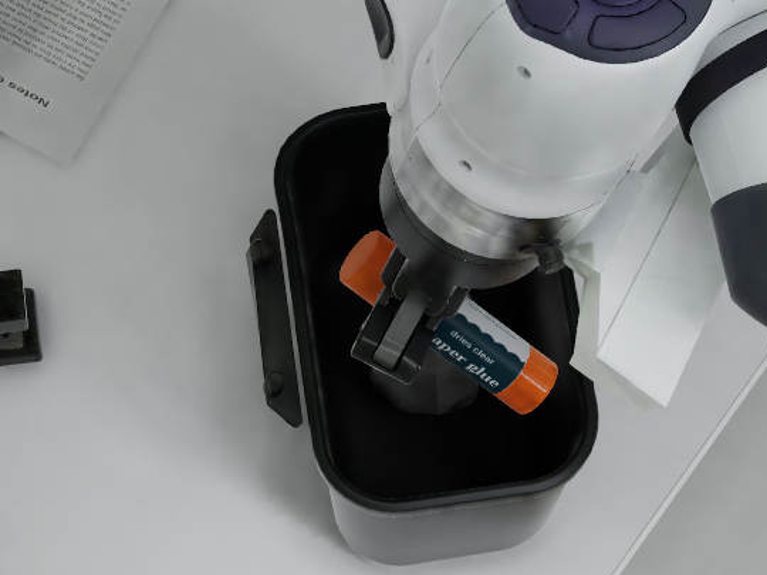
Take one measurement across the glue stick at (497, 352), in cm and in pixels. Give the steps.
Actual size ~ 2.7 cm
Edges: (476, 381), (513, 332)
Size in the image = sqrt((513 - 476)**2 + (381 - 332)**2) = 61 px
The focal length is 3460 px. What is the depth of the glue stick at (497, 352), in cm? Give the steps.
Distance = focal length * actual size / size in the image = 3460 * 2.7 / 61 = 153.1 cm
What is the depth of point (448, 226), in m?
1.296
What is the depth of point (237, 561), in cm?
168.8
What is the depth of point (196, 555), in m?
1.689
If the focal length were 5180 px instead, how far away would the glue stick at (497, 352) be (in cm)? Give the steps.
Distance = focal length * actual size / size in the image = 5180 * 2.7 / 61 = 229.3 cm
